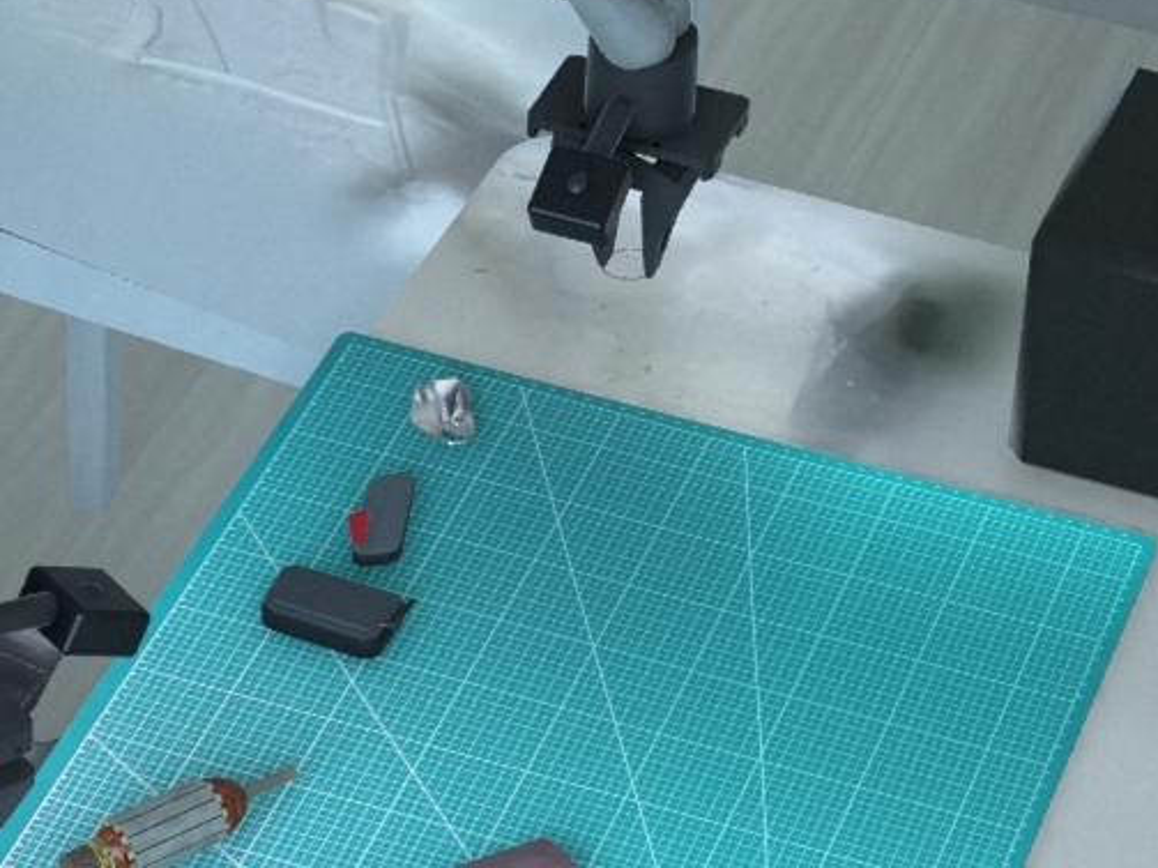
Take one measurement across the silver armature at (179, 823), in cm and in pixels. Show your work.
Actual span ≈ 3.1 cm
Endpoints: (165, 791), (193, 853)
Span in the image = √((193 - 165)² + (853 - 791)²) = 68 px
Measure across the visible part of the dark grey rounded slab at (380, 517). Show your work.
Actual span ≈ 2.8 cm
Endpoints: (352, 512), (407, 523)
Span in the image = √((407 - 352)² + (523 - 512)²) = 56 px
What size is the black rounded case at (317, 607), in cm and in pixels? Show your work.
Actual span ≈ 6.7 cm
Endpoints: (267, 592), (397, 632)
Span in the image = √((397 - 267)² + (632 - 592)²) = 136 px
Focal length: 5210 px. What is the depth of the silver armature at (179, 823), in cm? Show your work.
Distance from the camera = focal length · actual span / span in the image = 5210 · 3.1 / 68 = 237.5 cm
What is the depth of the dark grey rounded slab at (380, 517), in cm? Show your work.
Distance from the camera = focal length · actual span / span in the image = 5210 · 2.8 / 56 = 260.5 cm
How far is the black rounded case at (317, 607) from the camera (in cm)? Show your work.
Distance from the camera = focal length · actual span / span in the image = 5210 · 6.7 / 136 = 256.7 cm
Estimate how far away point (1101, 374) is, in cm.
262.4
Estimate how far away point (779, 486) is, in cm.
265.2
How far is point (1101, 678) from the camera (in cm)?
254.4
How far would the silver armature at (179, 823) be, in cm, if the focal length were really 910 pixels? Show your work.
Distance from the camera = focal length · actual span / span in the image = 910 · 3.1 / 68 = 41.5 cm
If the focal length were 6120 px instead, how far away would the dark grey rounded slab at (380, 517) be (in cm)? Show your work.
Distance from the camera = focal length · actual span / span in the image = 6120 · 2.8 / 56 = 306.0 cm
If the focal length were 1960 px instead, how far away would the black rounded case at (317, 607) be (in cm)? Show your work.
Distance from the camera = focal length · actual span / span in the image = 1960 · 6.7 / 136 = 96.6 cm
